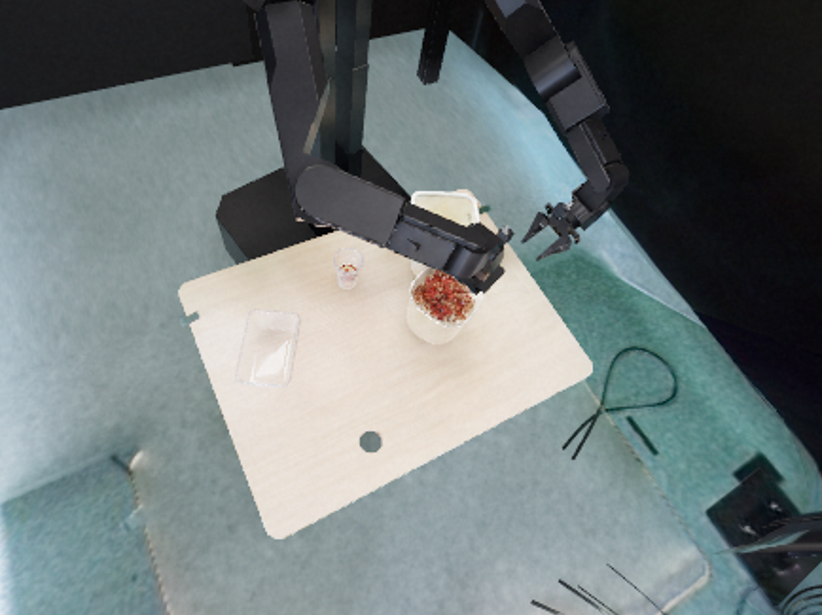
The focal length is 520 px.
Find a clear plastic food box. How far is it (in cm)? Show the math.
Position in the image: (264, 358)
Opposite edges: (261, 385), (274, 310)
Size in pixels = √((274 − 261)² + (385 − 310)²) = 76 px
Actual size ≈ 16.2 cm
Distance from the camera = focal length × actual size / size in pixels = 520 × 16.2 / 76 = 110.8 cm
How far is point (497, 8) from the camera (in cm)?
102.6
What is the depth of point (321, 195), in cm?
78.5
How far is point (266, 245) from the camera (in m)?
1.680
